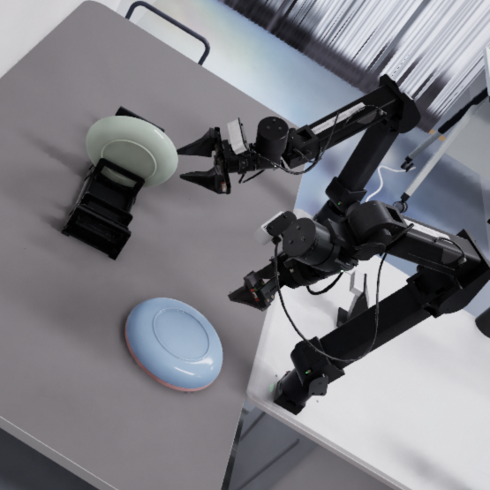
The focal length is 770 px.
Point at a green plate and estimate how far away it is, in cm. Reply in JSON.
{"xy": [114, 143], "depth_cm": 155.8}
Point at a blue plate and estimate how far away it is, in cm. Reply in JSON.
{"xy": [170, 358], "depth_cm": 136.2}
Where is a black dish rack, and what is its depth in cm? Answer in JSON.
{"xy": [91, 214], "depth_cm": 145.9}
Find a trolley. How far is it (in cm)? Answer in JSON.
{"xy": [200, 63], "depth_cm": 312.1}
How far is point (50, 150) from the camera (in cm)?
166.1
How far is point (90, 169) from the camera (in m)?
1.651
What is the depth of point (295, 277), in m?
1.181
